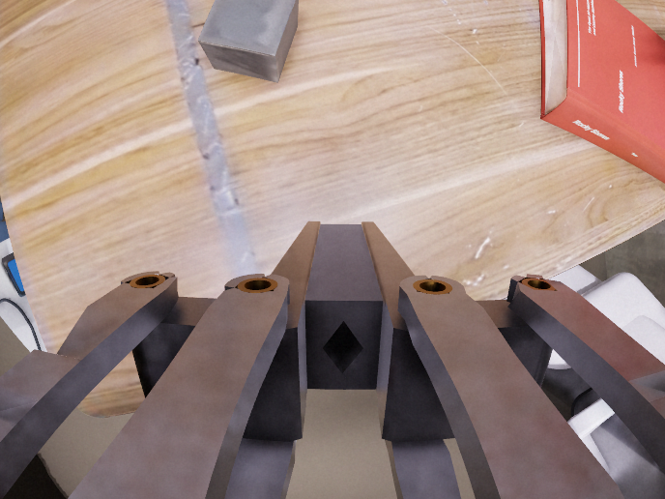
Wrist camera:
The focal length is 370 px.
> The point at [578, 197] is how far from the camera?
approx. 30.4 cm
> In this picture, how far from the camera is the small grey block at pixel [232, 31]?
approx. 20.8 cm
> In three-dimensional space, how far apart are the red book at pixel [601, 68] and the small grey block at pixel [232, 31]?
approx. 32.3 cm
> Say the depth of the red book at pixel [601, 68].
approx. 25.4 cm
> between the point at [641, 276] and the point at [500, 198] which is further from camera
the point at [641, 276]
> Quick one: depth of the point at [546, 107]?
approx. 28.6 cm
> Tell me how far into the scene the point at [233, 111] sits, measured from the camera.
approx. 26.5 cm
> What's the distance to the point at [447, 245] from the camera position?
approx. 29.4 cm
